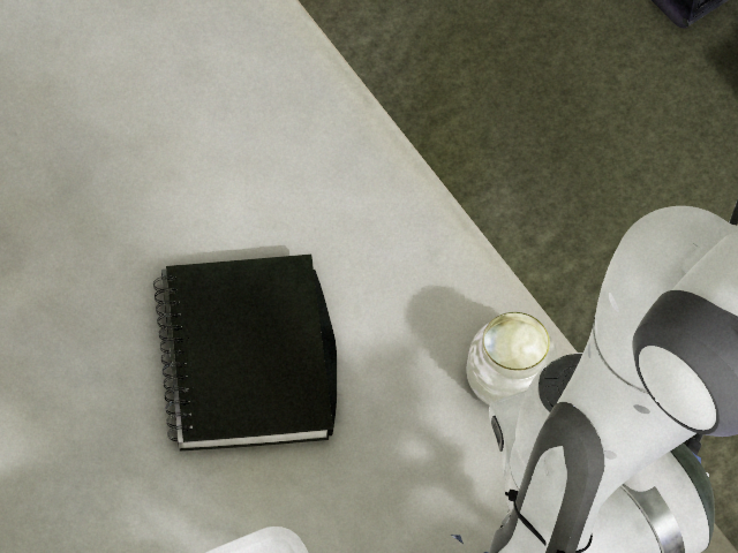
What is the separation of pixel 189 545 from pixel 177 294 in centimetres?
24.2

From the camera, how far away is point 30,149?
3.11 m

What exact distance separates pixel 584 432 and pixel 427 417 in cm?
61.1

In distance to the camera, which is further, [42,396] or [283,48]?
[283,48]

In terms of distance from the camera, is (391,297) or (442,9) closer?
(391,297)

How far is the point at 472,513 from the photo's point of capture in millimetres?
2939

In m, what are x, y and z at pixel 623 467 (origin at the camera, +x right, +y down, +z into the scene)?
(0.181, 0.136, 2.394)

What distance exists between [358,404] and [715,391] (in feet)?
2.82

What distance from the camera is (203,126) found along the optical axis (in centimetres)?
313.3

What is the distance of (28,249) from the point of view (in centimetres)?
305.5

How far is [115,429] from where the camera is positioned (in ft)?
9.73

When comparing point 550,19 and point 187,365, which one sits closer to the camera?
point 187,365

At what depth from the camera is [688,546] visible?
8.387 feet

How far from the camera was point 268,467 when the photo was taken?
9.687 feet

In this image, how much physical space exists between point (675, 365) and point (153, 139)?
1048 mm

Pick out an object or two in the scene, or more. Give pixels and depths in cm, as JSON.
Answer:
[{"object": "black spiral notebook", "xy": [243, 343], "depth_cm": 299.0}]

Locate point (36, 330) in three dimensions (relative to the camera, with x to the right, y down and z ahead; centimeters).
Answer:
(-29.8, 4.8, 301.3)

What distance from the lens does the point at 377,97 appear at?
12.121 ft
